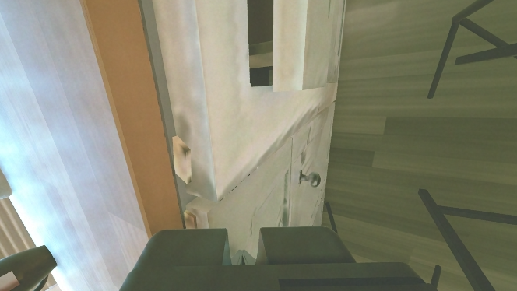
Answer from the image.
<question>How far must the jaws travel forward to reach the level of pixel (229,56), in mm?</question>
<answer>8 mm ahead.</answer>
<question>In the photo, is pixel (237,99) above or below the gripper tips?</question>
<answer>In the photo, pixel (237,99) is above the gripper tips.</answer>
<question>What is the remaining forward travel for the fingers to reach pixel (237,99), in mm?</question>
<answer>Pixel (237,99): 12 mm.</answer>
